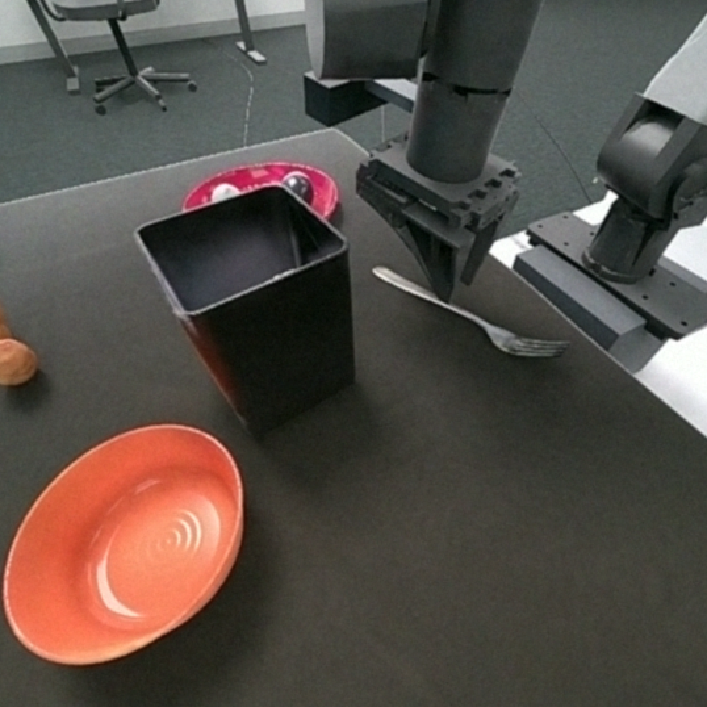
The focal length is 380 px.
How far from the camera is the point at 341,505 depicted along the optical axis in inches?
9.78

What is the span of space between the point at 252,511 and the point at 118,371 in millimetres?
184

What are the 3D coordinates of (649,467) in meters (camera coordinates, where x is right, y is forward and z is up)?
(0.208, 0.252, -0.080)

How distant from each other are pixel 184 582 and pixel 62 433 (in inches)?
6.40

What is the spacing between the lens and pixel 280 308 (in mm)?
209

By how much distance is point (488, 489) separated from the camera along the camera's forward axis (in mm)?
249

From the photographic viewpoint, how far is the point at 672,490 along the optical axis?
9.47 inches

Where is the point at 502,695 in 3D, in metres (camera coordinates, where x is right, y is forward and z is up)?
(0.076, 0.182, -0.173)

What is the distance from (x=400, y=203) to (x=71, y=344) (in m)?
0.321

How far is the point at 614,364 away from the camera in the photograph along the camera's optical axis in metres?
0.310

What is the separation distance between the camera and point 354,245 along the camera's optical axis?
438mm

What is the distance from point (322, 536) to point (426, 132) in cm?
26.4

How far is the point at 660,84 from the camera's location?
0.274 meters

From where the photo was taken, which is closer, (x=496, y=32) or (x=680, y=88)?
(x=496, y=32)

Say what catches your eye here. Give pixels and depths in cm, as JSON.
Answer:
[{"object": "black bin", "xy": [209, 251], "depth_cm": 26.8}, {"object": "orange bowl", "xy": [105, 522], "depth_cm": 24.4}, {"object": "silver fork", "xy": [549, 351], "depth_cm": 29.8}]

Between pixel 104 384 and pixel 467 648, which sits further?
pixel 104 384

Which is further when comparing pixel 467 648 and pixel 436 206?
pixel 436 206

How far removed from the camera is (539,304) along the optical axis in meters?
0.360
